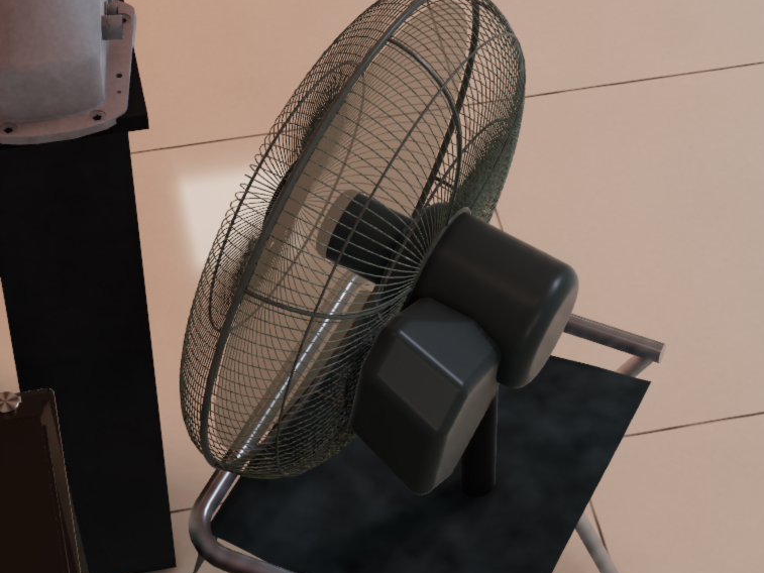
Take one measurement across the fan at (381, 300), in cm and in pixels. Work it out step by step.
True size ≈ 43.9 cm
Edge pixels: (305, 472), (507, 20)
Size in pixels = √((507 - 305)² + (472 - 20)²) = 495 px
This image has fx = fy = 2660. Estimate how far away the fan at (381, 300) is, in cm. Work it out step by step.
Depth = focal length × true size / size in pixels = 2660 × 43.9 / 495 = 235.9 cm
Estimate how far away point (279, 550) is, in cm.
252.7
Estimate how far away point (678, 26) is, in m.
3.685
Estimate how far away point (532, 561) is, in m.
2.508
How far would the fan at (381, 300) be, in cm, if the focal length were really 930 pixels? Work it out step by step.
Depth = focal length × true size / size in pixels = 930 × 43.9 / 495 = 82.5 cm
